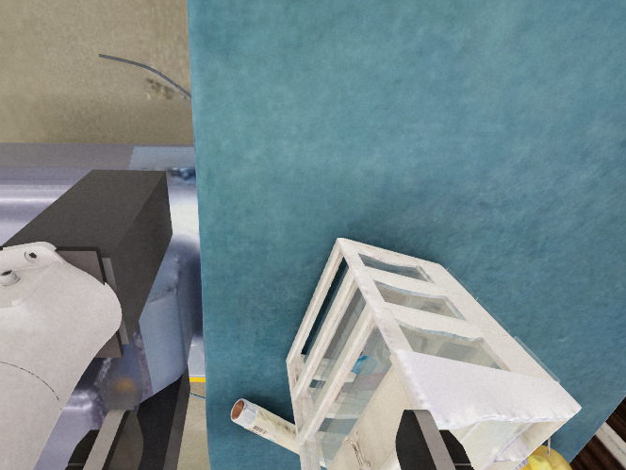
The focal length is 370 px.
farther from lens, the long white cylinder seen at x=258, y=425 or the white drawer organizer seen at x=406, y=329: The long white cylinder
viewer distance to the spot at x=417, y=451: 11 centimeters
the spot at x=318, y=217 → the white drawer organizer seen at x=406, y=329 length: 16 centimeters
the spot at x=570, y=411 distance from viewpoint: 29 centimeters
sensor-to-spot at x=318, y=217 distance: 42 centimeters
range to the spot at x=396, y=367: 27 centimeters
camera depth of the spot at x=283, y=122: 37 centimeters
